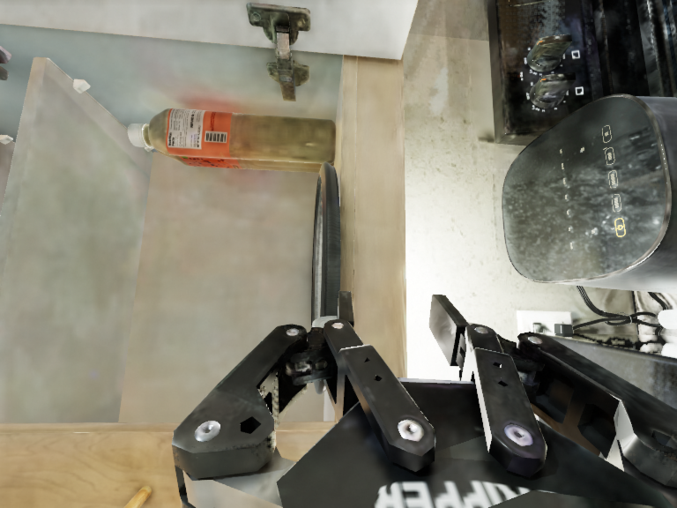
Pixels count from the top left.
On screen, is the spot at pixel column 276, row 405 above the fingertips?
no
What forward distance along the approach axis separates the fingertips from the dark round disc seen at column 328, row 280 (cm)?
7.5 centimeters
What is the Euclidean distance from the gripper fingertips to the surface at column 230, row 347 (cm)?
44.7 centimeters
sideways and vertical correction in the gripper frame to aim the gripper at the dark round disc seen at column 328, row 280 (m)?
left 0.040 meters / down 0.012 meters
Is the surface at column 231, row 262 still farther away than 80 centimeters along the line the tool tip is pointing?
no
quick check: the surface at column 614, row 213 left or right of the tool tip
right
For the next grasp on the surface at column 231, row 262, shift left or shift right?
left
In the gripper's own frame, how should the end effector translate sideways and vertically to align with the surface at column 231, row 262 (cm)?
left 24.2 centimeters / down 8.8 centimeters
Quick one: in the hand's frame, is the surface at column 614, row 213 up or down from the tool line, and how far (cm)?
up 2.6 centimeters
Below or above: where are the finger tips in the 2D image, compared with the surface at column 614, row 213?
below
